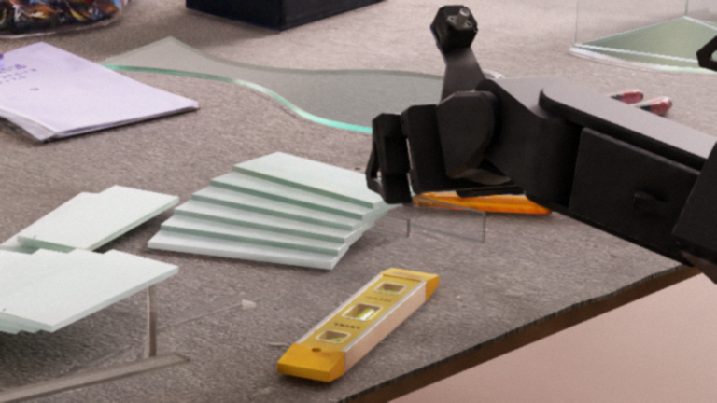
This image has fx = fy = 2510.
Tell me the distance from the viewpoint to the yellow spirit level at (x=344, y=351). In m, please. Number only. 1.76
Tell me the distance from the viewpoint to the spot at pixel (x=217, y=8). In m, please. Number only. 2.75
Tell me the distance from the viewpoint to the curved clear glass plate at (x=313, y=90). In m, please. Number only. 2.46
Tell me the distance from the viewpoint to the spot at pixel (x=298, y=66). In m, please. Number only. 2.57
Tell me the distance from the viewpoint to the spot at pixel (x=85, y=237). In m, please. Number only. 1.98
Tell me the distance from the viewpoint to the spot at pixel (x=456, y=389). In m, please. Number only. 3.72
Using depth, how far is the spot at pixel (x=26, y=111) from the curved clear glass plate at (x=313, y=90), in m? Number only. 0.30
